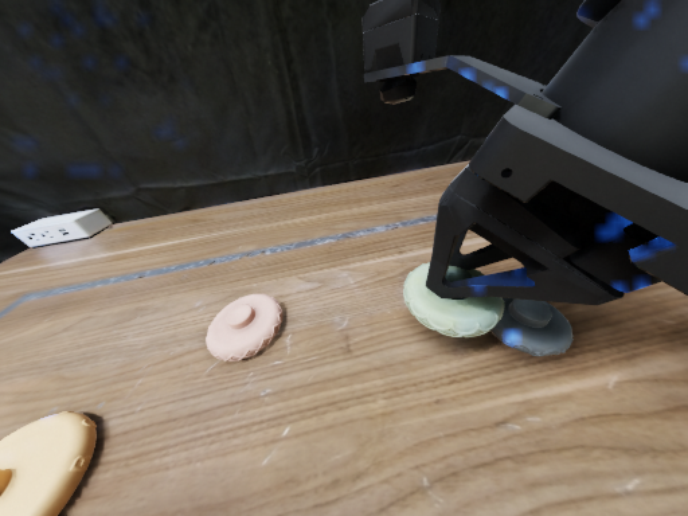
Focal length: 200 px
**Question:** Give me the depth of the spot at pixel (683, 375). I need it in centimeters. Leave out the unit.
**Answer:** 14.3

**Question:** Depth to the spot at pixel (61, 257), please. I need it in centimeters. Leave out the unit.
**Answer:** 42.3

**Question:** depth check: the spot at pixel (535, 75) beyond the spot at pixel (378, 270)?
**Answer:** Yes

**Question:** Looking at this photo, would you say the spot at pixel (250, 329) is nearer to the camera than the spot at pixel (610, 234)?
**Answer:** No

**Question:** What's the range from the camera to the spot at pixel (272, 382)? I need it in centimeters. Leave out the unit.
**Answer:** 17.6

